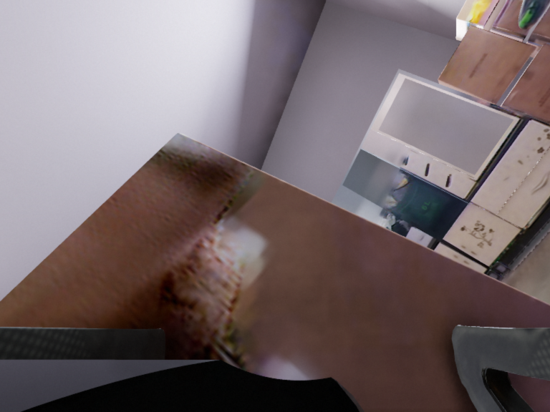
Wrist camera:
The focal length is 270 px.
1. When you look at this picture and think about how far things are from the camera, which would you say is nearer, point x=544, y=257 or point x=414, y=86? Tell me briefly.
point x=544, y=257
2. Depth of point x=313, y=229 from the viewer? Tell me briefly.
Its depth is about 0.12 m.
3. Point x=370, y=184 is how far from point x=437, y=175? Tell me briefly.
Roughly 0.42 m.
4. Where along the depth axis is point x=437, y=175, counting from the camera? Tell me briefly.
Estimated at 1.59 m.
